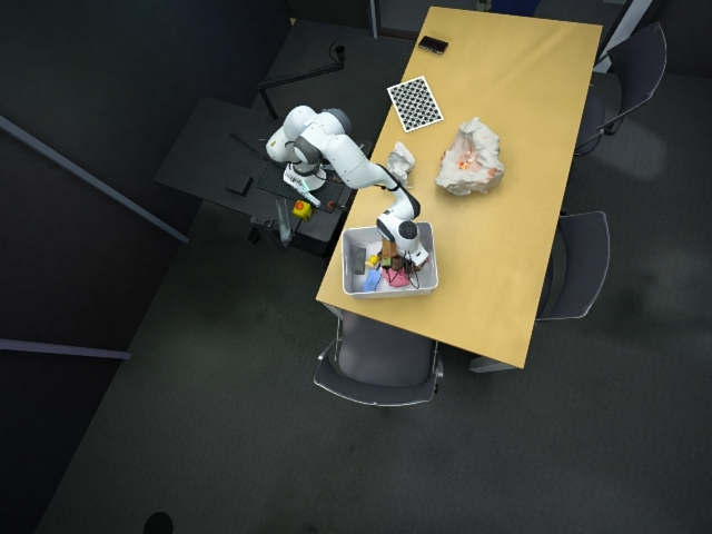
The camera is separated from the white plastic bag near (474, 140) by 1.6 metres.
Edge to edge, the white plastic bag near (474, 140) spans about 0.3 metres.
